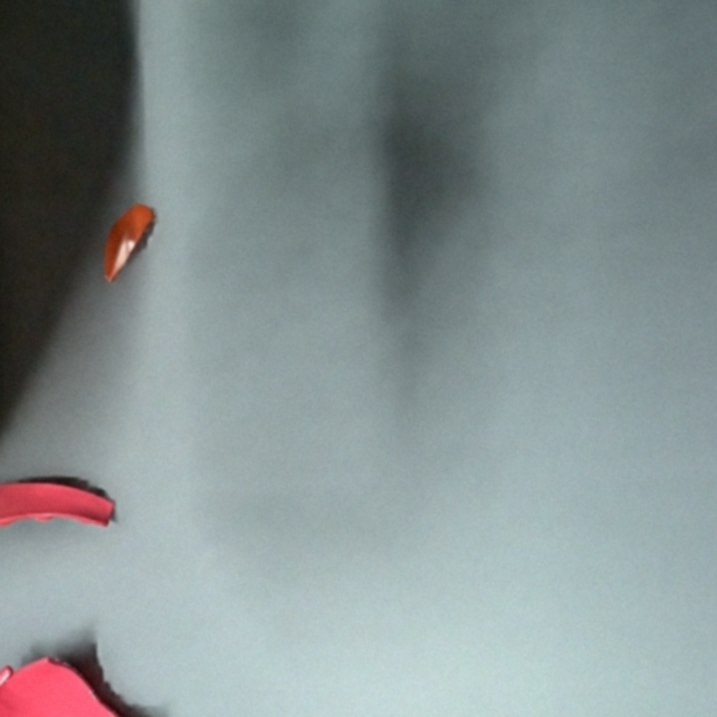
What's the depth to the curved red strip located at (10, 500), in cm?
30.3 centimetres.
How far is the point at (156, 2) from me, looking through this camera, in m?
0.300 metres or so.
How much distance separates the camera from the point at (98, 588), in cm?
Approximately 30.3 centimetres.
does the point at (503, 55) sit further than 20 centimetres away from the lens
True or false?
true
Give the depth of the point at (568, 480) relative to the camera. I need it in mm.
274 millimetres, roughly.
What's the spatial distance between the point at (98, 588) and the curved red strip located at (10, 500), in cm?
Straight line: 2.8 centimetres.
